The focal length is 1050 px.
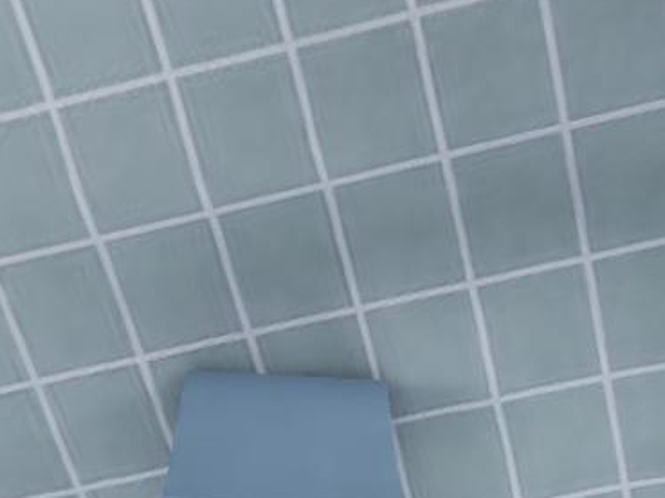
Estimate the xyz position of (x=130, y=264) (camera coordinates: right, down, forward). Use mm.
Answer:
(-68, 5, 351)

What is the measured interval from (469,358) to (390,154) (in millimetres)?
82

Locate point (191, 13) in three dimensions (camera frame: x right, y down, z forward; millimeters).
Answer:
(-43, -72, 317)

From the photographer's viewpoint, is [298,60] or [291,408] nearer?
[298,60]

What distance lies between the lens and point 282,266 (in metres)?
0.354

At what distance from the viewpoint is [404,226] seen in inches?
13.74

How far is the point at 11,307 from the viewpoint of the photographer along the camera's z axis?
1.171 ft

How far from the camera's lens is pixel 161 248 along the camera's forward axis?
1.144 ft

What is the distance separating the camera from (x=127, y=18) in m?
0.317

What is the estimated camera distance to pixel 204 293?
14.06 inches

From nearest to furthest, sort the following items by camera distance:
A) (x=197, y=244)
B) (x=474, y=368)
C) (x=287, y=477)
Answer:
(x=287, y=477), (x=197, y=244), (x=474, y=368)

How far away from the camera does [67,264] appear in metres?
0.350

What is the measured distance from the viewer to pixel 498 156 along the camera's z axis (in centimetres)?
33.9

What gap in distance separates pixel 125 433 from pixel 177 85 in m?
0.132

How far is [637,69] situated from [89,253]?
7.34 inches

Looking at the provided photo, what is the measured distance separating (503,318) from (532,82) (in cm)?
8.5

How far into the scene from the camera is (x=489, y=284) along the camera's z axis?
359 mm

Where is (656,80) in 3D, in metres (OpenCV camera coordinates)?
(0.101, -0.053, 0.329)

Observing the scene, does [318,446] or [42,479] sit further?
[42,479]

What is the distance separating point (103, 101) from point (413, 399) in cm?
15.1

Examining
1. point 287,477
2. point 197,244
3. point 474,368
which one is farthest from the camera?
point 474,368

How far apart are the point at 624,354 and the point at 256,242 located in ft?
0.442

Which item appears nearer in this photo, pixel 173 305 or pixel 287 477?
pixel 287 477
